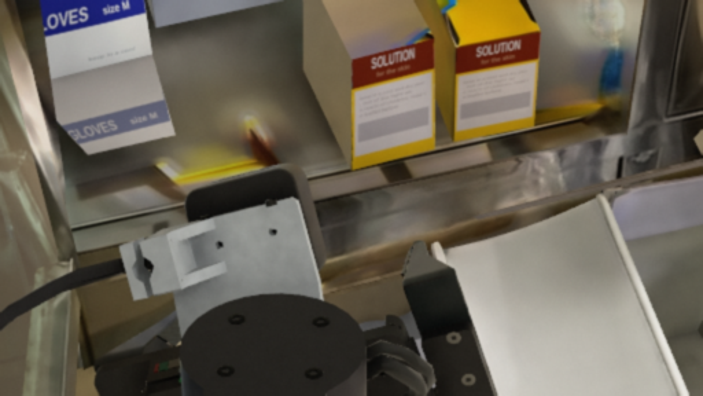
**Depth check: is the point at column 275, row 219 in front of the glove box located at column 136, row 110 from the camera's point of view?**
Yes.

**Depth check: is the point at column 157, row 92 in front of the point at column 7, row 8 from the camera's point of view?**
No.

**Depth check: is the point at column 32, row 24 in front of the solution box located at column 381, row 99 from the camera's point of view?**
Yes.

**I want to know how far the point at column 235, row 7 is from the camera.**
115.0 centimeters.

**How far does the point at column 150, row 112 lie from the point of view of this shot?**
107.2 centimeters.

**Is the point at column 479, row 125 at less than 80 centimeters from the camera?**
No.

**Estimate the true distance between the glove box located at column 136, row 110 and the solution box located at column 381, row 99.**
16.6 centimeters.

**Please estimate how far the point at column 157, row 92 lies from the point at column 7, row 8.**
24.8 centimeters.

